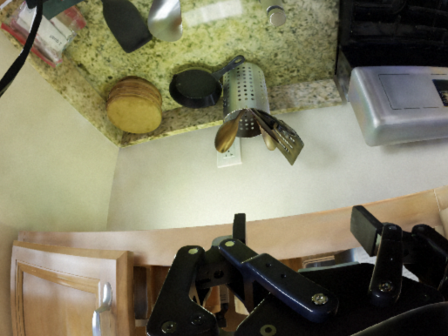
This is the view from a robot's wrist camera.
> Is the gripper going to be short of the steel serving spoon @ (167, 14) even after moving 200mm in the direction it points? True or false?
false
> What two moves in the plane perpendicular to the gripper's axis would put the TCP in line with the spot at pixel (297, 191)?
right: 79mm, then down: 108mm
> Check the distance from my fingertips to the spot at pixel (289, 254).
57mm
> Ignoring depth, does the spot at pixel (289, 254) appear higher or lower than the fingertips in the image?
lower
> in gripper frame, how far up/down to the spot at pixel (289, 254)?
down: 51mm
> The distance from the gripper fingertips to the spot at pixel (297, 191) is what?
388mm
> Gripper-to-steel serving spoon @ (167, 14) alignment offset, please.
left: 139mm, then up: 211mm
